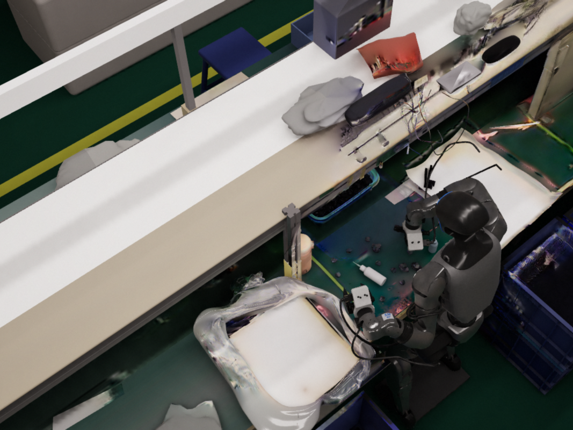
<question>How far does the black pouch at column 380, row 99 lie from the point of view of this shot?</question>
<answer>2.24 m.</answer>
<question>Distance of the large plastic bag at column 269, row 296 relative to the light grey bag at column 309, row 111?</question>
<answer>0.59 m.</answer>
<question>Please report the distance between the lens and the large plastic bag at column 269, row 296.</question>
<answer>2.26 m.</answer>
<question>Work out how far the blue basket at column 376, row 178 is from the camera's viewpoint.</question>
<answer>2.57 m.</answer>
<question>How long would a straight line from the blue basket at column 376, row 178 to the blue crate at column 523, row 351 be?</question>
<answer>1.00 m.</answer>
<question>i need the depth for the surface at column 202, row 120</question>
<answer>2.29 m.</answer>
